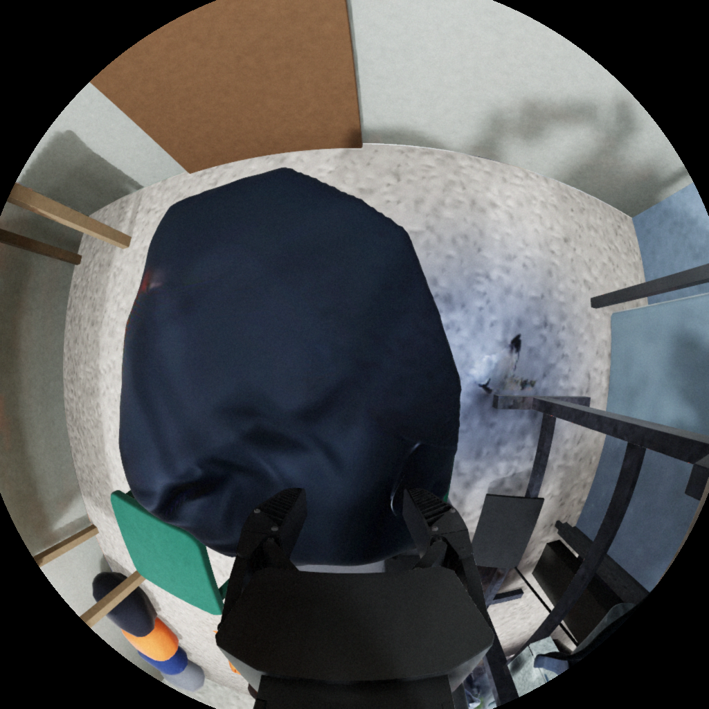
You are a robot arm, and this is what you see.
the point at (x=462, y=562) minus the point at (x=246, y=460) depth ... -14.0 centimetres
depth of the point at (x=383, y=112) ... 64.3 centimetres
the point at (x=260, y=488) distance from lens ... 22.7 centimetres
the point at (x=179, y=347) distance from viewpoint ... 22.5 centimetres
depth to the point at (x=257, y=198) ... 23.7 centimetres
